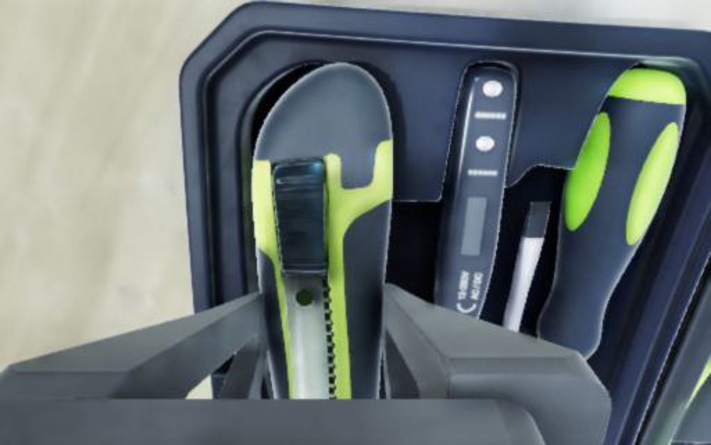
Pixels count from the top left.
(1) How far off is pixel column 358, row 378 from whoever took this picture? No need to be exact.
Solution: ~5 in.
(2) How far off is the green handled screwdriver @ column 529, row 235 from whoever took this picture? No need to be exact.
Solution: ~5 in.
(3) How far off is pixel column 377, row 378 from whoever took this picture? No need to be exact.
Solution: ~5 in.
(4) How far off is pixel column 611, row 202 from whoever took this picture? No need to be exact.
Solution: ~5 in.
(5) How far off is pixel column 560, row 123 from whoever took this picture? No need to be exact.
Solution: ~5 in.
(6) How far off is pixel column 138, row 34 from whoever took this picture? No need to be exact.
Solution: ~6 in.
